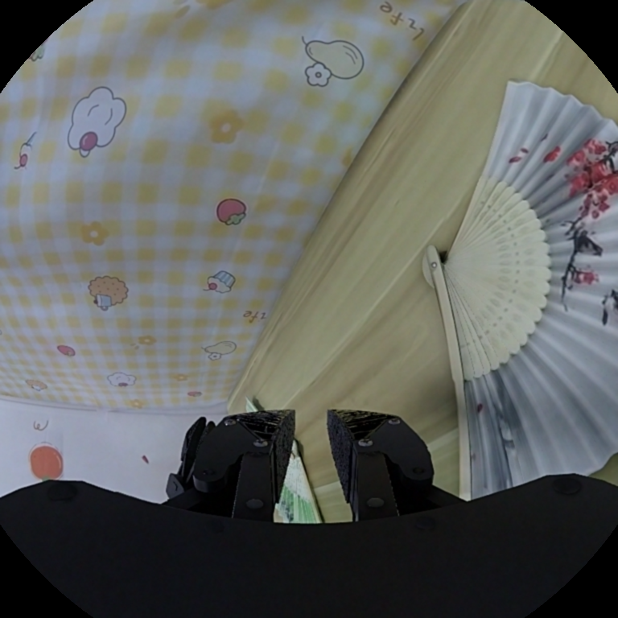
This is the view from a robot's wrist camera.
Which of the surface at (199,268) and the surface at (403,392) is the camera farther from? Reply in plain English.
Between the surface at (199,268) and the surface at (403,392), the one lying at greater depth is the surface at (199,268).

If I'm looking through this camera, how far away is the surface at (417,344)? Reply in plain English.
The surface at (417,344) appears at a camera distance of 207 mm.

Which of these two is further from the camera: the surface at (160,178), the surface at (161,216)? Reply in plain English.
Of the surface at (160,178) and the surface at (161,216), the more distant from the viewpoint is the surface at (161,216).

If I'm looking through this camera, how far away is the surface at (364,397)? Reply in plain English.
The picture puts the surface at (364,397) at a depth of 254 mm.

